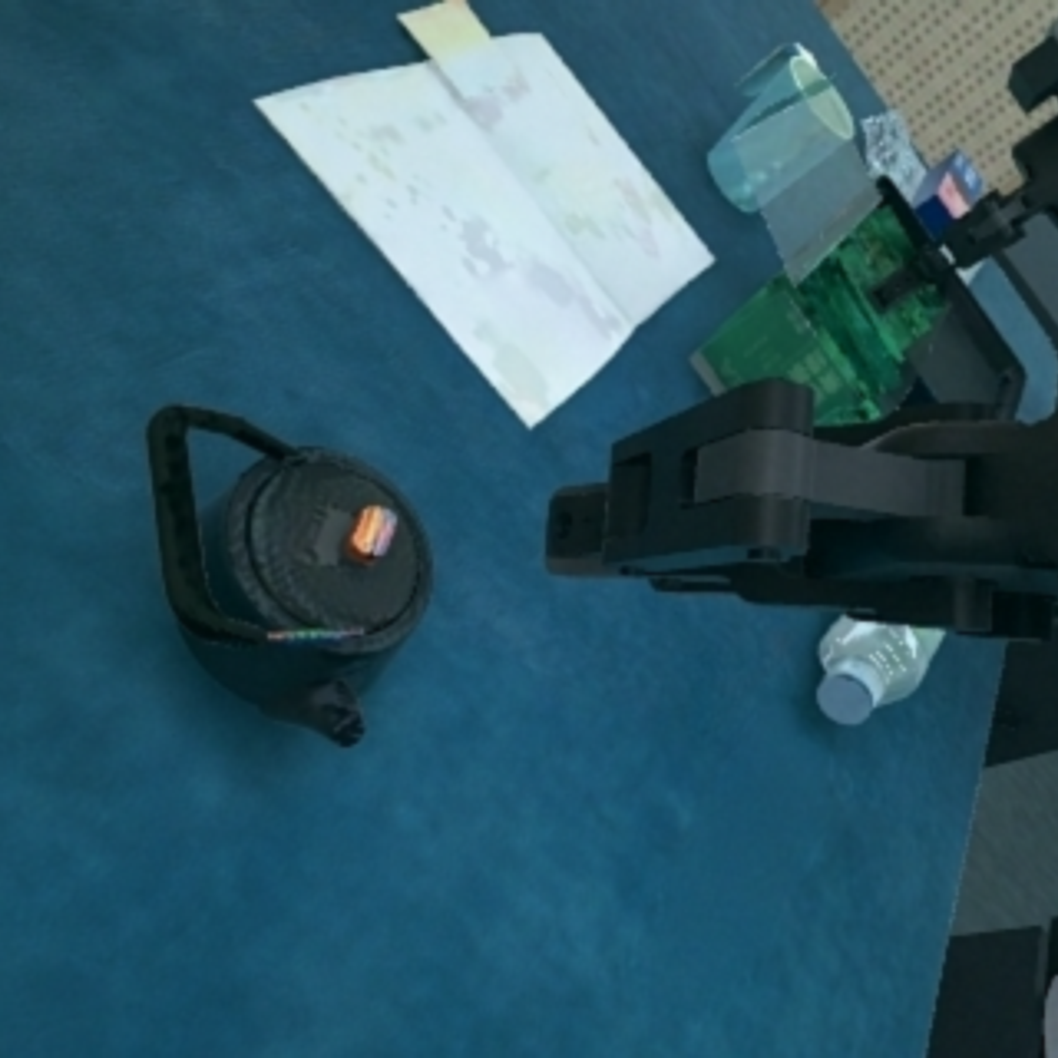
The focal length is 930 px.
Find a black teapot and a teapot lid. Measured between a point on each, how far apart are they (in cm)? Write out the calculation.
Black teapot: pixel (338, 659), depth ≈ 31.3 cm
Teapot lid: pixel (309, 560), depth ≈ 31.4 cm
Offset across the image ≈ 3.5 cm
Depth offset = 31.4 − 31.3 = 0.1 cm
Distance = √(offset across the image² + depth offset²) = √(3.5² + 0.1²) = 3.5 cm
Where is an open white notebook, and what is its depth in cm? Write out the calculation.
Position in the image: (540, 252)
Edges: (394, 66), (627, 340)
Span in pixels = √((627 − 394)² + (340 − 66)²) = 360 px
Real span ≈ 21.3 cm
Distance = focal length × real span / span in pixels = 930 × 21.3 / 360 = 55.0 cm
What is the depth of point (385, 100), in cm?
53.1
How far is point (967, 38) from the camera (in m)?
1.60
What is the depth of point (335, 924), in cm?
32.7
